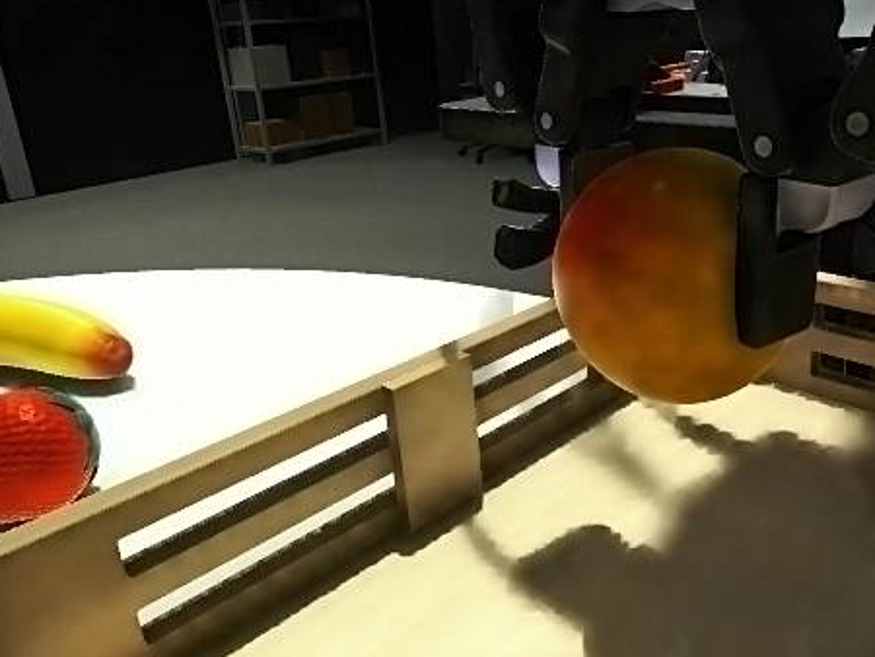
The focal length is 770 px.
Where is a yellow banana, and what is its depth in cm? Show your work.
Location: (63, 343)
Edges: (27, 368), (32, 297)
Size in the image = √((32 − 27)² + (368 − 297)²) = 71 px
True size ≈ 3.4 cm
Depth = focal length × true size / size in the image = 770 × 3.4 / 71 = 36.9 cm
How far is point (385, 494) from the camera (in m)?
0.24
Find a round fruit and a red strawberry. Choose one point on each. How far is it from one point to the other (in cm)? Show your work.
Round fruit: at (673, 243), depth ≈ 15.6 cm
Red strawberry: at (28, 459), depth ≈ 24.1 cm
Difference across the image ≈ 19.9 cm
Depth difference = 24.1 − 15.6 = 8.5 cm
Distance = √(difference across the image² + depth difference²) = √(19.9² + 8.5²) = 21.6 cm
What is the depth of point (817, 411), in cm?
29.1
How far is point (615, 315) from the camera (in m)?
0.16
